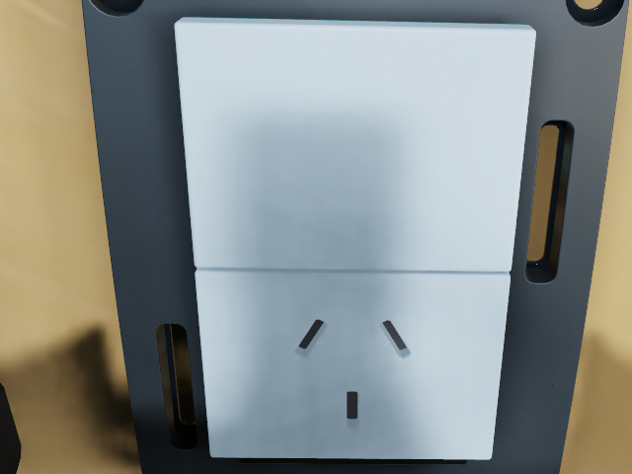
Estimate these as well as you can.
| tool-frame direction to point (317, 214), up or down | up |
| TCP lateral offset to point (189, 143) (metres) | 0.024 to the left |
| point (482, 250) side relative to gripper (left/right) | right |
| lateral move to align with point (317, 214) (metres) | 0.006 to the left |
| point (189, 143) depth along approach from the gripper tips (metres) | 0.022 |
